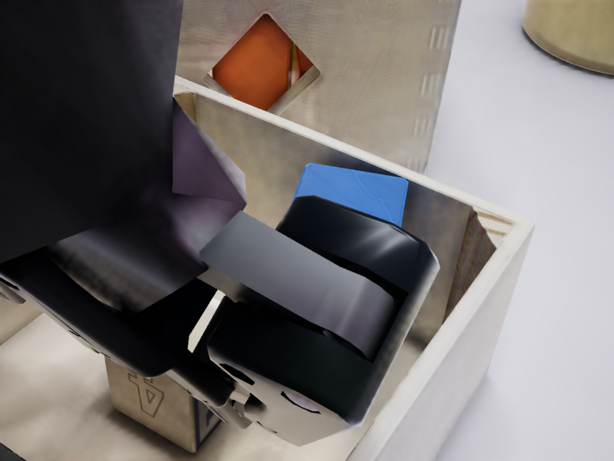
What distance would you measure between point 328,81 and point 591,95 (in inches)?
6.55

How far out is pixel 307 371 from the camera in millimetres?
101

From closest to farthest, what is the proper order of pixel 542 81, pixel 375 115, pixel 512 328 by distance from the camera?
1. pixel 512 328
2. pixel 375 115
3. pixel 542 81

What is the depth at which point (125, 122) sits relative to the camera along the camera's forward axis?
8.6 cm

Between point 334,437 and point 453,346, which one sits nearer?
point 453,346

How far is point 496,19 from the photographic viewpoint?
1.464 ft

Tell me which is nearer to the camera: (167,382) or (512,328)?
(167,382)

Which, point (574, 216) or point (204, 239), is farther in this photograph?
point (574, 216)

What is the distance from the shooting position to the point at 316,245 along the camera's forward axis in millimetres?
110

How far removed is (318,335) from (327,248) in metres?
0.013

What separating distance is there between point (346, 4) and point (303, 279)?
184mm

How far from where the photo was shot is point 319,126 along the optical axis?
0.983ft

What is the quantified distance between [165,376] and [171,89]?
0.117 metres

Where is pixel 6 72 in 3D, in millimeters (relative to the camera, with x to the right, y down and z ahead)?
(-27, -14, 70)

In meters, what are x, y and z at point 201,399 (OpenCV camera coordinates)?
(-0.022, 0.035, 0.161)

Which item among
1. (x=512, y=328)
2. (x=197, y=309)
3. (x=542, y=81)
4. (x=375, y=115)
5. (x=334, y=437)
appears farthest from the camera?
(x=542, y=81)

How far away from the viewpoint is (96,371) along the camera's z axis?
0.233m

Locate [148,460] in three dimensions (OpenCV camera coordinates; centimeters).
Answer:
(-4.3, 6.2, 21.1)

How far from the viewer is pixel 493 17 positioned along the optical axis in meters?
0.448

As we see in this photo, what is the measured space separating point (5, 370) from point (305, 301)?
157 millimetres

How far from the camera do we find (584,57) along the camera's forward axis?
1.314 feet

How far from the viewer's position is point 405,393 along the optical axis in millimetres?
162
